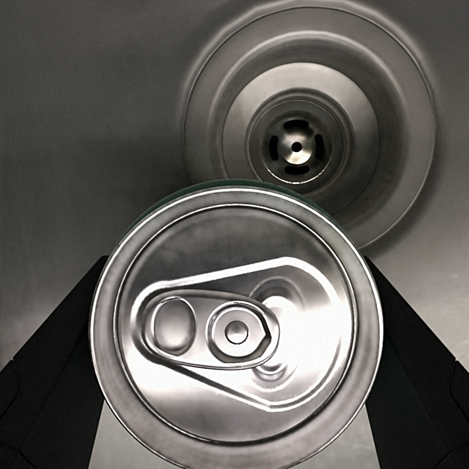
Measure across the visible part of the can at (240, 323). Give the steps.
True span ≈ 5.4 cm
Endpoints: (88, 323), (383, 323)
Span in the image = 383 - 88 = 295 px
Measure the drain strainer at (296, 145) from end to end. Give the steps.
True span ≈ 4.1 cm
Endpoints: (296, 109), (296, 184)
Span in the image = 184 - 109 = 75 px
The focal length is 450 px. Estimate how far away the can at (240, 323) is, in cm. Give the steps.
Distance from the camera = focal length * true span / span in the image = 450 * 5.4 / 295 = 8.2 cm
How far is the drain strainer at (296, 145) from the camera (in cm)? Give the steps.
Distance from the camera = focal length * true span / span in the image = 450 * 4.1 / 75 = 24.6 cm
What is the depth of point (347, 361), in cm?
8.6
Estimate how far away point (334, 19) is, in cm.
20.0
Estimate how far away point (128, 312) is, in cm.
8.4
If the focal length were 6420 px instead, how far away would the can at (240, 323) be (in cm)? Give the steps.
Distance from the camera = focal length * true span / span in the image = 6420 * 5.4 / 295 = 117.5 cm
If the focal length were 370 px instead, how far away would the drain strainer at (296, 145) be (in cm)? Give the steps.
Distance from the camera = focal length * true span / span in the image = 370 * 4.1 / 75 = 20.2 cm
